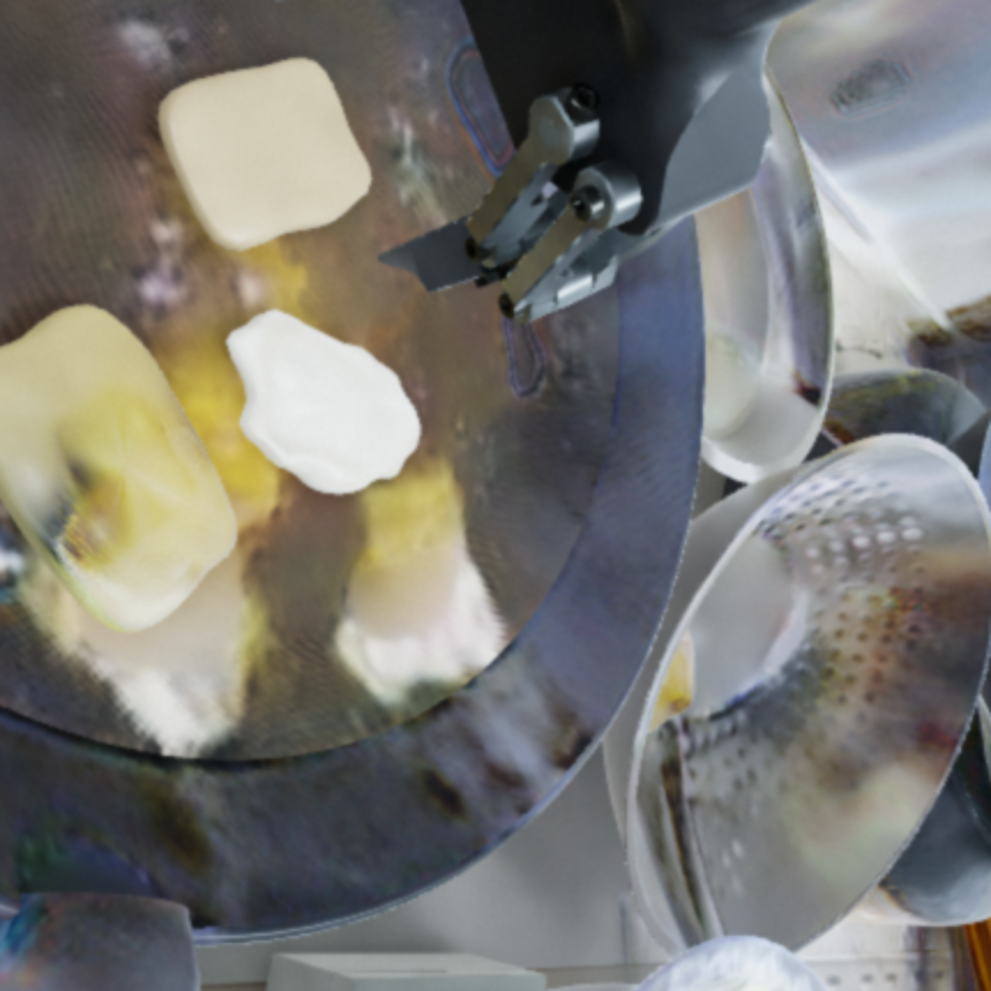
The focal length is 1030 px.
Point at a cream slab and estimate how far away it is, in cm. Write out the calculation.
Location: (236, 125)
Edges: (229, 71), (298, 230)
Apparent size = √((298 − 229)² + (230 − 71)²) = 173 px
Physical size ≈ 4.8 cm
Distance = focal length × physical size ÷ apparent size = 1030 × 4.8 ÷ 173 = 28.6 cm
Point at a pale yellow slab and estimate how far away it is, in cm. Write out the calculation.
Location: (116, 457)
Edges: (23, 336), (177, 606)
Apparent size = √((177 − 23)² + (606 − 336)²) = 311 px
Physical size ≈ 7.3 cm
Distance = focal length × physical size ÷ apparent size = 1030 × 7.3 ÷ 311 = 24.2 cm
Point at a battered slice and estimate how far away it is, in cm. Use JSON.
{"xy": [312, 397], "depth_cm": 29.5}
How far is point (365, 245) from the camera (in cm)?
33.0
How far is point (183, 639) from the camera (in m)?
0.256
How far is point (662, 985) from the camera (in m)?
0.308
